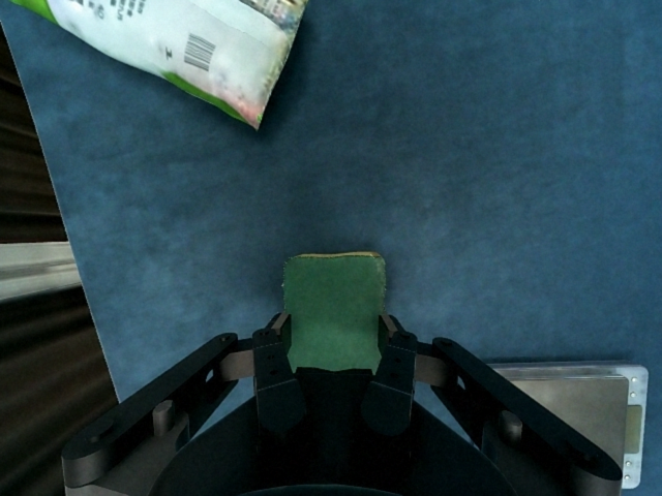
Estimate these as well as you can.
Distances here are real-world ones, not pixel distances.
- How long would a straight line from point (457, 277) to point (161, 417) be? Tell me briefly.
- Approximately 18.3 cm.
- What's the z-distance of point (54, 89) from the camera? Tell me briefly.
- 15.5 cm or so.
- Camera-to-point (405, 361) range? Tell me briefly.
- Depth: 7.5 cm.
- Is point (349, 320) further away from the camera than point (400, 290)? Write 1 for yes and 0 for no.
- 0
- In this image, is point (581, 409) over 7 cm away from the camera? Write 1 for yes and 0 for no.
- 1
- distance camera point (161, 417)
Tell me briefly.
- Approximately 5.8 cm.
